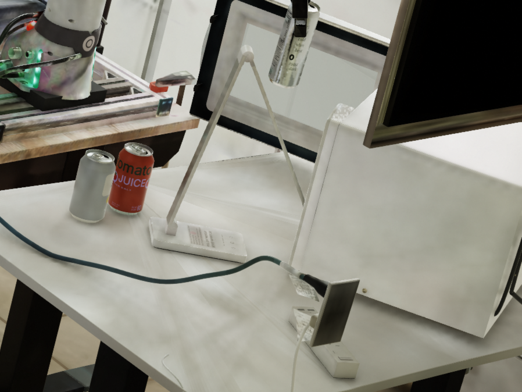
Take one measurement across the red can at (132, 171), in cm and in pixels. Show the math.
True size ~ 13.3 cm
Edges: (122, 213), (140, 143)
Apparent size = sqrt((140 - 122)**2 + (213 - 143)**2) = 72 px
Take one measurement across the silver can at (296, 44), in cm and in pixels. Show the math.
True size ~ 5.7 cm
Edges: (279, 39), (309, 48)
Apparent size = sqrt((309 - 279)**2 + (48 - 39)**2) = 31 px
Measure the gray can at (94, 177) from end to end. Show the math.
True size ~ 13.4 cm
Edges: (84, 222), (101, 150)
Apparent size = sqrt((101 - 84)**2 + (222 - 150)**2) = 74 px
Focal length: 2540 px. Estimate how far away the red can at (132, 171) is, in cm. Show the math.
Depth = focal length * true size / apparent size = 2540 * 13.3 / 72 = 469.2 cm
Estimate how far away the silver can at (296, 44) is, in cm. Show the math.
Depth = focal length * true size / apparent size = 2540 * 5.7 / 31 = 467.0 cm
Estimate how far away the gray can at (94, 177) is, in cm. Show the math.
Depth = focal length * true size / apparent size = 2540 * 13.4 / 74 = 459.9 cm
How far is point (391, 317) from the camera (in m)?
4.517
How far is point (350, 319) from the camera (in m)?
4.471
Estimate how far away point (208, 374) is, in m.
4.149
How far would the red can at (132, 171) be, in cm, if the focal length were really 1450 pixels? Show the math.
Depth = focal length * true size / apparent size = 1450 * 13.3 / 72 = 267.8 cm
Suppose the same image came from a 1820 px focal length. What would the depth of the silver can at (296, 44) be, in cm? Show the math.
Depth = focal length * true size / apparent size = 1820 * 5.7 / 31 = 334.6 cm
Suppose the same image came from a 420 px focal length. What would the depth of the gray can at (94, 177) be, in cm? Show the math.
Depth = focal length * true size / apparent size = 420 * 13.4 / 74 = 76.1 cm
